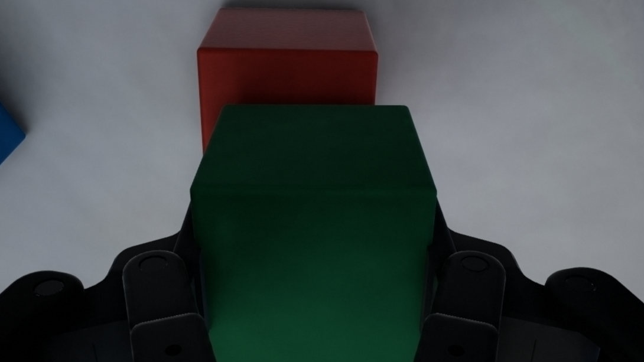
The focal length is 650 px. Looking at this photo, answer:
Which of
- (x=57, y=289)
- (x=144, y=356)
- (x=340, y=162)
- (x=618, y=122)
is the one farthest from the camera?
(x=618, y=122)

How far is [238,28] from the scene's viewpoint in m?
0.194

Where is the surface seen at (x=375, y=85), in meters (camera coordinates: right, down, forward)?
(0.015, -0.026, 0.180)

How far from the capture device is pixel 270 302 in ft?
0.466

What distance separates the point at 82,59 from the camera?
22.6cm

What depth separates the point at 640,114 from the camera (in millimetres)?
239

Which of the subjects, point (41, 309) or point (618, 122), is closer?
point (41, 309)

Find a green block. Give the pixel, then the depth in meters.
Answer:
(347,180), 0.133 meters

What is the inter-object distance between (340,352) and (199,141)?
0.118 metres

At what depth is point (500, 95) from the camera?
23.5 cm

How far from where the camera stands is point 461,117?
0.238 m

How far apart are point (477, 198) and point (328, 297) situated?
129 millimetres

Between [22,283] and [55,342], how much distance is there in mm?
13

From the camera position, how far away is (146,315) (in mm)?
111

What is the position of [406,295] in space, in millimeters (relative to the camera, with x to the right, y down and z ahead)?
(18, 25, 141)

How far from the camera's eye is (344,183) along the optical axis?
0.430 ft

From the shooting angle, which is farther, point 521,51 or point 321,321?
point 521,51

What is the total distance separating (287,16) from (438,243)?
103mm
